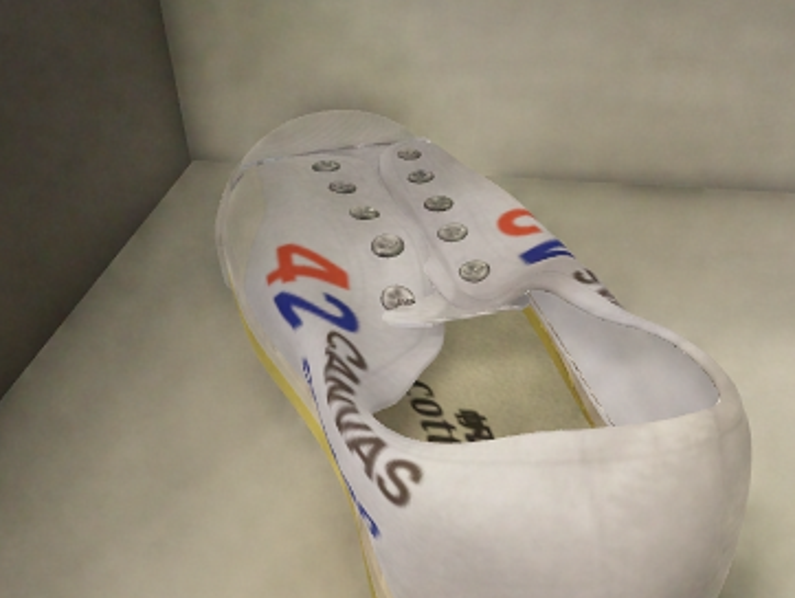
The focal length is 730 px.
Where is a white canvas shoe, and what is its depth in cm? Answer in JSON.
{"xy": [479, 467], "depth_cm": 11.4}
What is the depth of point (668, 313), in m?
0.250
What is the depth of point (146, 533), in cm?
17.8
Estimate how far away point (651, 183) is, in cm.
32.6
